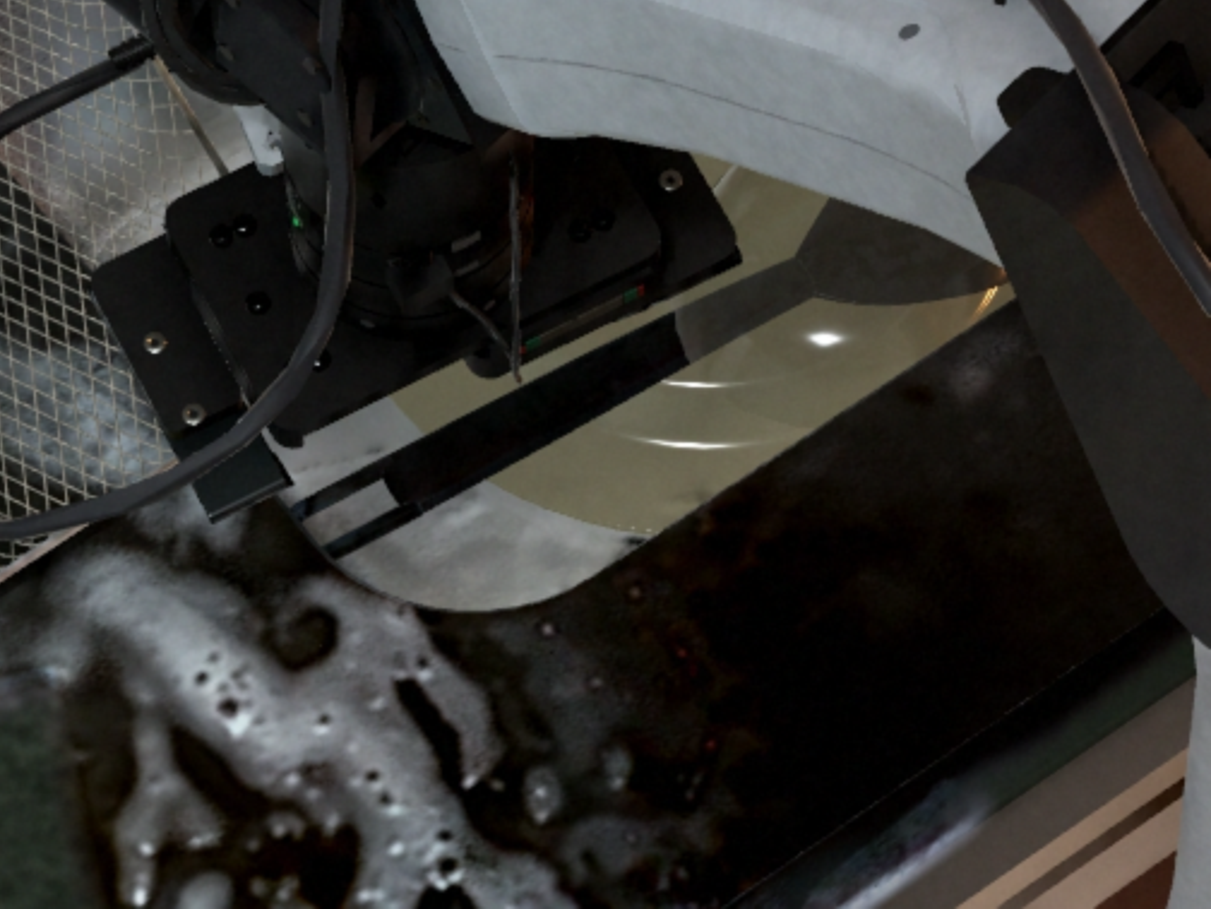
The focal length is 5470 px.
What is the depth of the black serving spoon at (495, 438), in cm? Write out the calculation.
True size: about 2.0 cm
Opposite edges: (479, 406), (510, 466)
Apparent size = sqrt((510 - 479)^2 + (466 - 406)^2) = 68 px
Distance = focal length * true size / apparent size = 5470 * 2.0 / 68 = 160.9 cm
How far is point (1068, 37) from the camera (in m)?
0.956
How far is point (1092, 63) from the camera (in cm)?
94.6
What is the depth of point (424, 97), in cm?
112.0
